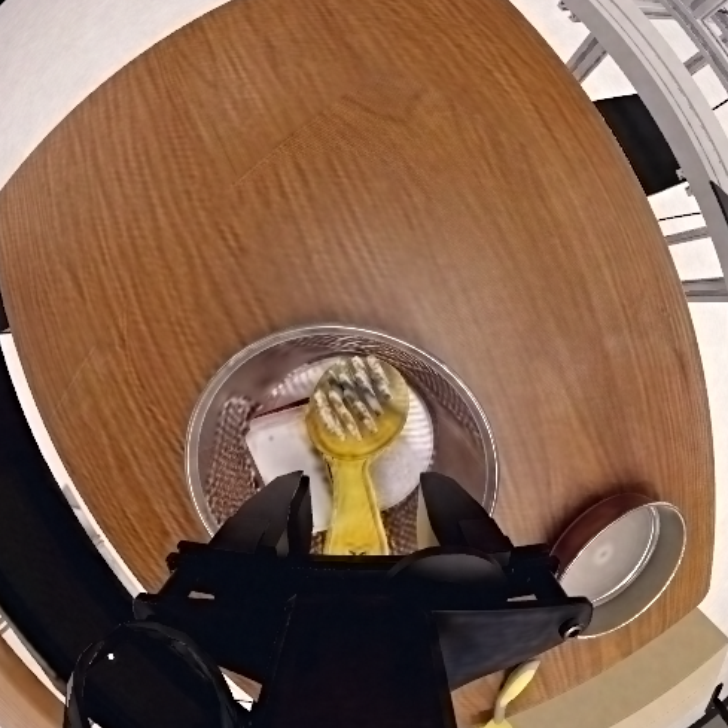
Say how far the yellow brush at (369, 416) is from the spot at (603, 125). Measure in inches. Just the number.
8.3
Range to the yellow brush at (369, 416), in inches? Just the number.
5.8
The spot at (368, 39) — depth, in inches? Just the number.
5.8
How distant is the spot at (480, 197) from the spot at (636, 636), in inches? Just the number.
14.1
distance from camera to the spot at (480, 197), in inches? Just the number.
6.2
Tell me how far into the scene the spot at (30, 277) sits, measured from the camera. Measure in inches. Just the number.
6.6
